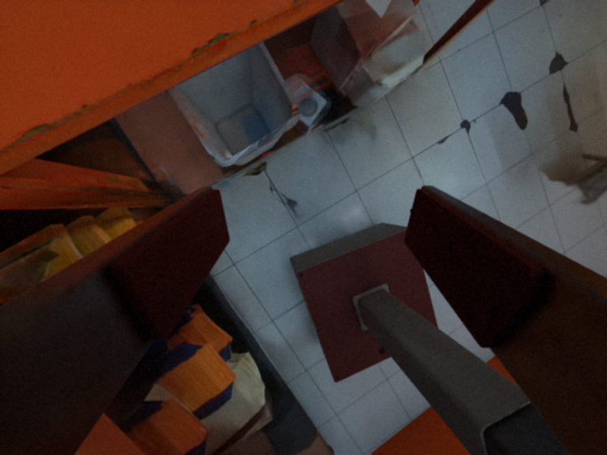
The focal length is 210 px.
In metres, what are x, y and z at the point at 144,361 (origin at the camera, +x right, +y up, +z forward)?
(-0.491, -0.413, 0.653)

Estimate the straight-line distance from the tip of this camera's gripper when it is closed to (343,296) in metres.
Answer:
0.94

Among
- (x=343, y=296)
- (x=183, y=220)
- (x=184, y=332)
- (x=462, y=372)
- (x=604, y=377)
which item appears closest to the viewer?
(x=604, y=377)

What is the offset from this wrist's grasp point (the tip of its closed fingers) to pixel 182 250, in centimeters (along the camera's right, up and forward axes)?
(-3.4, -1.0, -2.5)

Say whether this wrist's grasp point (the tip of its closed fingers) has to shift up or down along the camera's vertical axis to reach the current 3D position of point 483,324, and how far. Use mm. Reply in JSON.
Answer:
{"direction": "down", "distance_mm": 24}

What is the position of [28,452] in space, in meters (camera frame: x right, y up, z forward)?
(-0.034, -0.028, 0.026)

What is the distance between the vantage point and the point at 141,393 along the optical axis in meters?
0.68

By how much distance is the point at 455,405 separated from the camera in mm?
460

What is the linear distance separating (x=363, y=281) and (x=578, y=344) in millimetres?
987

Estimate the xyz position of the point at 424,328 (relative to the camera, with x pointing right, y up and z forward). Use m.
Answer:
(0.387, -0.321, 0.675)

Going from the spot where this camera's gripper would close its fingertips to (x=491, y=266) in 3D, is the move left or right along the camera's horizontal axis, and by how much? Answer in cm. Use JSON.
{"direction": "right", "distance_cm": 3.3}

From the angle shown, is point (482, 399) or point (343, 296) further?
point (343, 296)

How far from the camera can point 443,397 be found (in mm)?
494

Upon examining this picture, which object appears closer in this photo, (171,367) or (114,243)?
(114,243)

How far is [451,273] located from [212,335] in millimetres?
951

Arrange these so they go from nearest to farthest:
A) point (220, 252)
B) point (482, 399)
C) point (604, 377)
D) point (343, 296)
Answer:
point (604, 377) → point (220, 252) → point (482, 399) → point (343, 296)

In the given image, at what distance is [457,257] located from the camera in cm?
5.1

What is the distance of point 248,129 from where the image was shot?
99.1 cm

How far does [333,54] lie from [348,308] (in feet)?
3.66

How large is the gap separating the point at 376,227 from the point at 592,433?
1177 millimetres

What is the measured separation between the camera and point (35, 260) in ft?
1.88

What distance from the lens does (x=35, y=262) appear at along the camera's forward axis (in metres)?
0.57

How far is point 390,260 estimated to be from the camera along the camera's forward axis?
38.27 inches

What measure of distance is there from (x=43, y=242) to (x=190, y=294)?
0.85 m

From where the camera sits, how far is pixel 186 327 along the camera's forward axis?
805 mm

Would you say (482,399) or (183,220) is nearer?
(183,220)

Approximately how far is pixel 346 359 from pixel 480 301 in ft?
3.71
